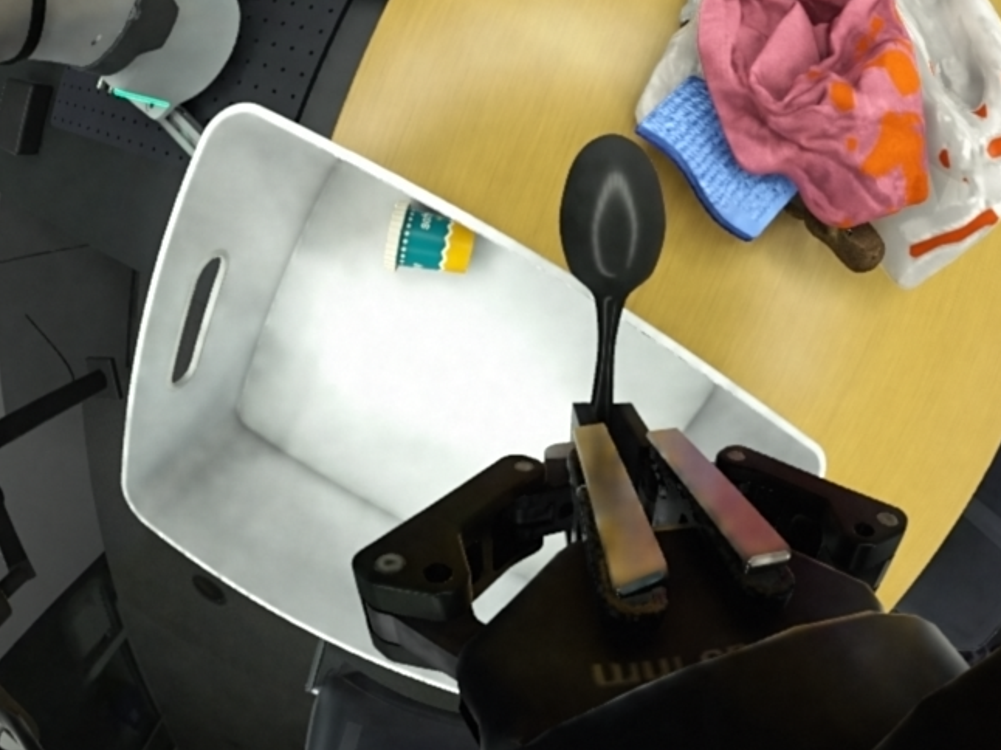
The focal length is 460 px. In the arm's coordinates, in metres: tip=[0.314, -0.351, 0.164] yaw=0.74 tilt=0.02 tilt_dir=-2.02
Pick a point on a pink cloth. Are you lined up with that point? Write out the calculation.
Pink cloth: at (792, 61)
Where the gripper would land: (560, 316)
Error right in the picture ≈ 0.144 m
Error up in the picture ≈ 0.188 m
Picture right, in the arm's axes = (cos(yaw), sin(yaw)) = (cos(0.74), sin(0.74)) = (0.738, 0.674)
Picture up, in the arm's axes = (-sin(yaw), cos(yaw)) = (-0.674, 0.738)
Move = error right · picture right + error up · picture up = 0.144 · (0.738, 0.674) + 0.188 · (-0.674, 0.738) = (-0.020, 0.236) m
Target = tip + move = (0.314, -0.351) + (-0.020, 0.236) = (0.294, -0.115) m
Distance to move = √((-0.020)² + 0.236²) = 0.237 m
Lined up (within 0.02 m)? 0.237 ≥ 0.02, so no
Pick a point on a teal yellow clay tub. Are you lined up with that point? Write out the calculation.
Teal yellow clay tub: at (443, 244)
Where the gripper would land: (560, 316)
Error right in the picture ≈ -0.082 m
Error up in the picture ≈ 0.059 m
Picture right, in the arm's axes = (cos(yaw), sin(yaw)) = (cos(0.74), sin(0.74)) = (0.738, 0.674)
Picture up, in the arm's axes = (-sin(yaw), cos(yaw)) = (-0.674, 0.738)
Move = error right · picture right + error up · picture up = -0.082 · (0.738, 0.674) + 0.059 · (-0.674, 0.738) = (-0.100, -0.012) m
Target = tip + move = (0.314, -0.351) + (-0.100, -0.012) = (0.214, -0.363) m
Distance to move = √((-0.100)² + (-0.012)²) = 0.101 m
Lined up (within 0.02 m)? 0.101 ≥ 0.02, so no
